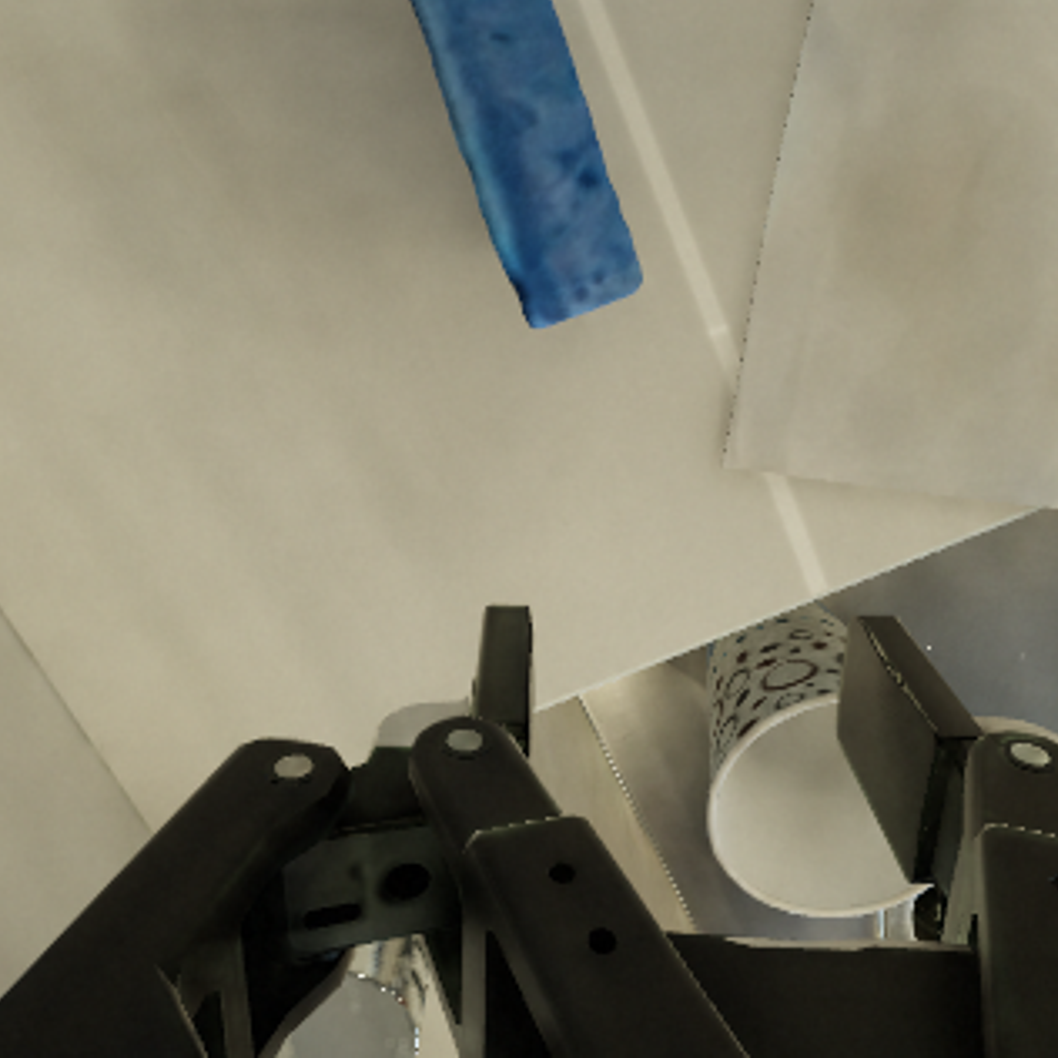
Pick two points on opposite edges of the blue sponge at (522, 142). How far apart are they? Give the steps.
True size ≈ 2.0 cm
Edge pixels: (465, 161), (592, 119)
Apparent size = √((592 − 465)² + (161 − 119)²) = 134 px
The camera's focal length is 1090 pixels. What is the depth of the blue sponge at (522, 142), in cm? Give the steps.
Distance from the camera = focal length × true size / apparent size = 1090 × 2.0 / 134 = 16.3 cm
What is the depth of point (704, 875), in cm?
49.7
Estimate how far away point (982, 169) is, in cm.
23.5
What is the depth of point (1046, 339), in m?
0.247
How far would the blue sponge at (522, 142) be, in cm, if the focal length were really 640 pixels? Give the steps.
Distance from the camera = focal length × true size / apparent size = 640 × 2.0 / 134 = 9.6 cm
